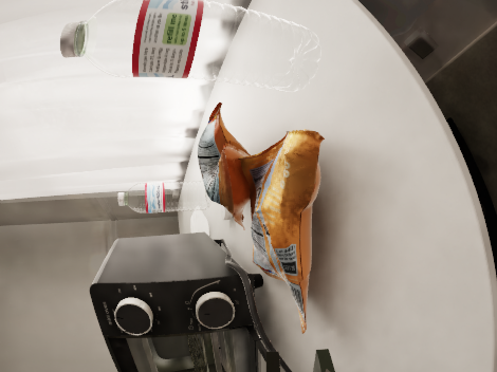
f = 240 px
The gap from the gripper tips to the clear water bottle at (277, 54) is around 199 millimeters.
Lining up the fingers on the orange snack bag at (278, 166) means moving them 10 millimeters to the left and 114 millimeters up.
For the jaws to reach the spot at pixel (233, 143), they need to travel 56 millimeters to the left, 145 millimeters up and 148 millimeters forward.
Moving straight along its axis, the tool tip reaches the level of the black power cord at (263, 337) after 41 millimeters.
The lateral offset of the black power cord at (263, 337) from the gripper fingertips is 20 millimeters to the left.
The separation between the fingertips and the spot at pixel (310, 183) measures 109 millimeters.
The lateral move that lines the hand up with the spot at pixel (289, 151) is 4 millimeters to the left.
